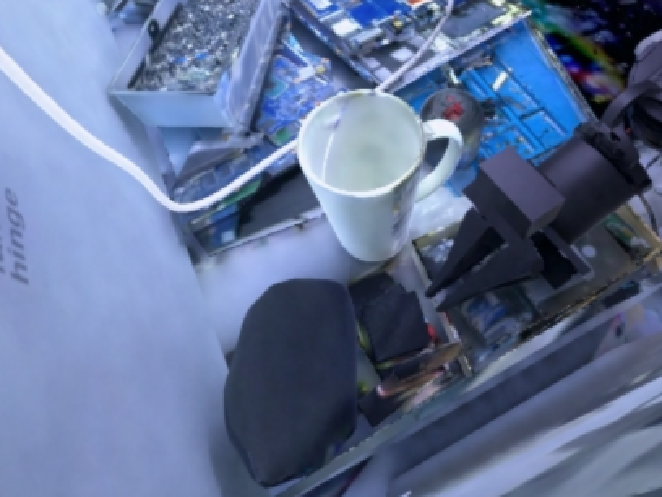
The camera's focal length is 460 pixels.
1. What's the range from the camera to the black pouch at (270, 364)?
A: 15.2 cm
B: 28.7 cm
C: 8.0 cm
B
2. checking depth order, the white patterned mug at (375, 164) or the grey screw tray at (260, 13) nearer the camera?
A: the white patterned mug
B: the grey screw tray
A
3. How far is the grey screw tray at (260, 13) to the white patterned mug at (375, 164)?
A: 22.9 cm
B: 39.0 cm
A
